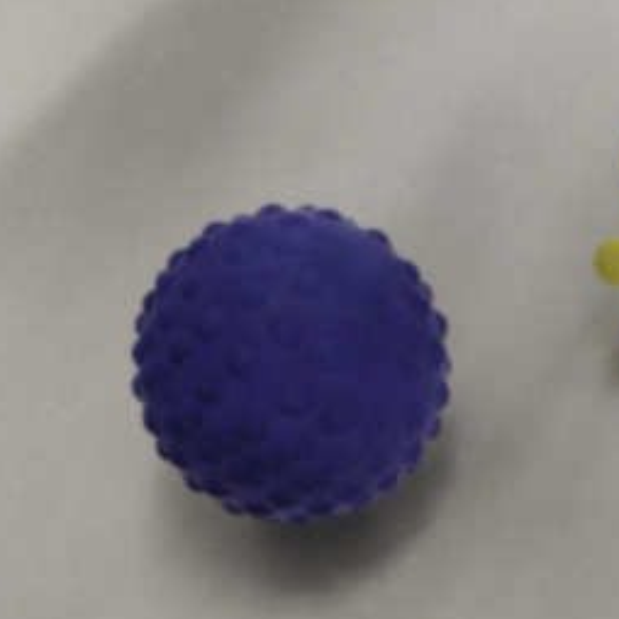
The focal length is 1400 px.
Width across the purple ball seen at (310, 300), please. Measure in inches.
Somewhere near 3.2 inches.
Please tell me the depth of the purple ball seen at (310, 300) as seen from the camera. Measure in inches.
Roughly 13.4 inches.
